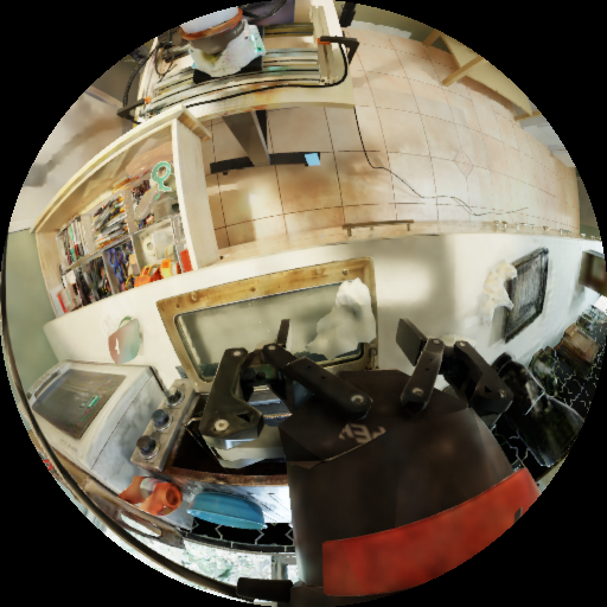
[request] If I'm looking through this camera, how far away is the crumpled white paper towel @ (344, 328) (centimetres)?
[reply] 28.1 centimetres
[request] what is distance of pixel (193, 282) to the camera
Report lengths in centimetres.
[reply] 34.1 centimetres
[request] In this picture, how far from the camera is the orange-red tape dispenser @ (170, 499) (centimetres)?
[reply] 16.7 centimetres
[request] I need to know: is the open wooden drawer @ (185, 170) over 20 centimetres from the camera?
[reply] yes
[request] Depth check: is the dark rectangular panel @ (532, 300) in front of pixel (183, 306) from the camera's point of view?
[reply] no
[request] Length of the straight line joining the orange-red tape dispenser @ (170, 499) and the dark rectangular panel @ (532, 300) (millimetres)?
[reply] 1022 millimetres
